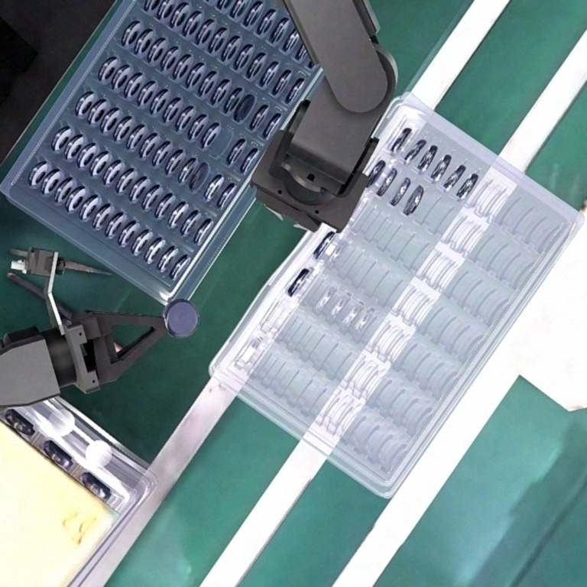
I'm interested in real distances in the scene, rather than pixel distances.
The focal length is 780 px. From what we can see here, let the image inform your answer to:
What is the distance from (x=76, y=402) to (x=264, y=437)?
251 millimetres

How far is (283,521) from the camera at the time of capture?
1019 mm

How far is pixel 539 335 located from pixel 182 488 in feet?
1.670

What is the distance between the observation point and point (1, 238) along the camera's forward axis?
3.378 ft

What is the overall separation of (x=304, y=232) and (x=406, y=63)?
0.857 feet

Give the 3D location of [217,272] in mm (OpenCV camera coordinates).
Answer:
(-100, -28, 1026)

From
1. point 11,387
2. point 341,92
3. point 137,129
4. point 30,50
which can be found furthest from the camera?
point 30,50

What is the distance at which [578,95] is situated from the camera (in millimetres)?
1024

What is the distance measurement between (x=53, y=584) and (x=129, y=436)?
0.234 meters

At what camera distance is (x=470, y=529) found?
1.016 meters

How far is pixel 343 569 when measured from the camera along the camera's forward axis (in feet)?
3.333

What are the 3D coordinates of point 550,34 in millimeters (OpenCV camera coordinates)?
(339, -341, 1027)

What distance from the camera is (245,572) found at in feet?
3.336

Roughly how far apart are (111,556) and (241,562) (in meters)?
0.169

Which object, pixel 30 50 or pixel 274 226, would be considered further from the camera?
pixel 30 50

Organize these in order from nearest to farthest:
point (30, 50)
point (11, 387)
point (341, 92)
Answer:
point (341, 92) < point (11, 387) < point (30, 50)

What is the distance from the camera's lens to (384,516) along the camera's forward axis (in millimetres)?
1016

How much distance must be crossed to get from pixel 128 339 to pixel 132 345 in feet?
0.834

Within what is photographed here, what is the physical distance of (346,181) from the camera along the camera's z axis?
0.700m

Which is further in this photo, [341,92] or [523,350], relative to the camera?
[523,350]

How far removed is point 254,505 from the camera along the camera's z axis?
102.0cm

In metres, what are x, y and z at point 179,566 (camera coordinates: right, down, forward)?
(-0.148, 0.357, 1.019)
